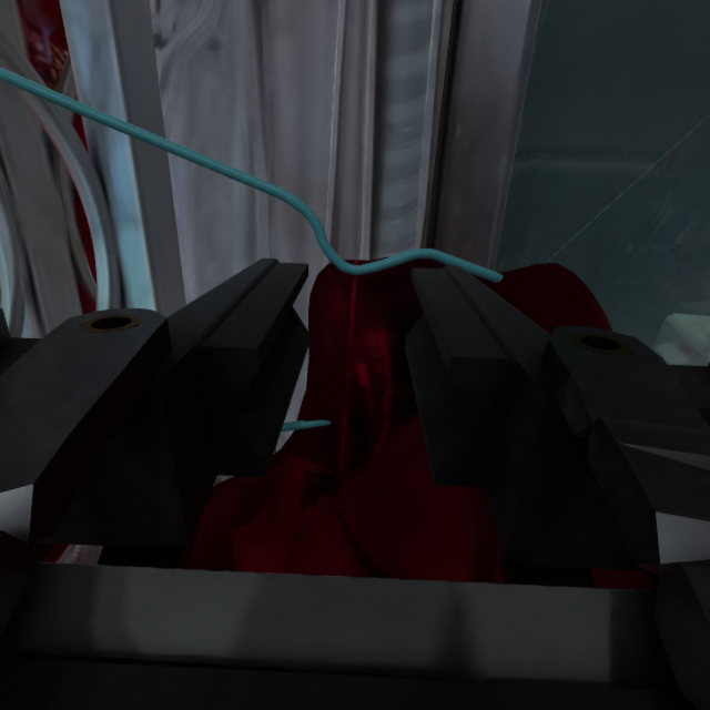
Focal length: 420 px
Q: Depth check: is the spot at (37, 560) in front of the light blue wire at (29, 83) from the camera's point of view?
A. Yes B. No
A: A
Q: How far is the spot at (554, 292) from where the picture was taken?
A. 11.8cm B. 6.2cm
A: A
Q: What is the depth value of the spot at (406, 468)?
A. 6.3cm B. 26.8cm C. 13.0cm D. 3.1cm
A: C
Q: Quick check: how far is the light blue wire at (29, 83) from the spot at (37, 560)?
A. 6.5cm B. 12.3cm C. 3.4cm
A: B
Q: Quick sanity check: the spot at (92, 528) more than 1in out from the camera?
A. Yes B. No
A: A
